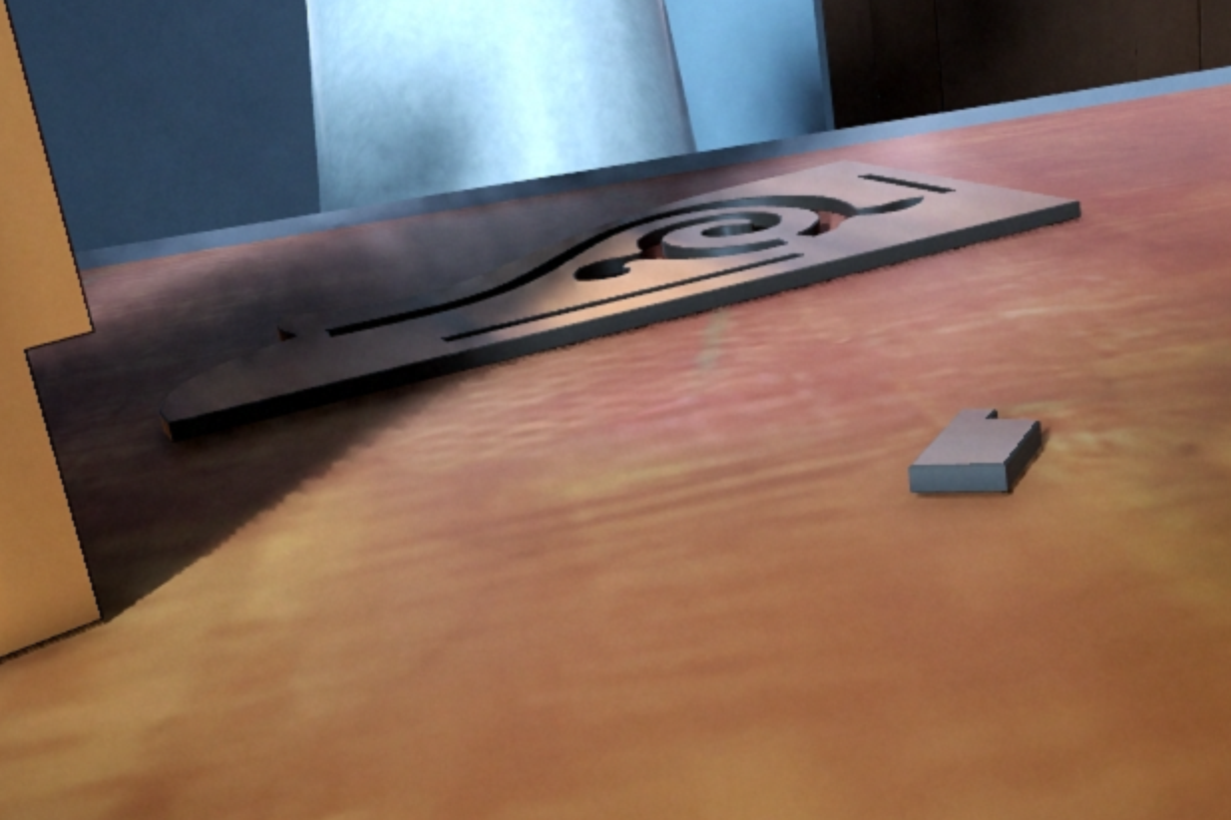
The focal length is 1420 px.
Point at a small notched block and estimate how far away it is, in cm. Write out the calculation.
Pixel: (996, 455)
Endpoints: (926, 450), (1037, 450)
Span in pixels = 1037 − 926 = 111 px
Real span ≈ 1.2 cm
Distance = focal length × real span ÷ span in pixels = 1420 × 1.2 ÷ 111 = 15.4 cm
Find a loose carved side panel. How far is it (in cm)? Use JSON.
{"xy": [555, 314], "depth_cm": 22.8}
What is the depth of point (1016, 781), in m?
0.097
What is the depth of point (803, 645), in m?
0.120
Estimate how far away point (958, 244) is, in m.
0.242
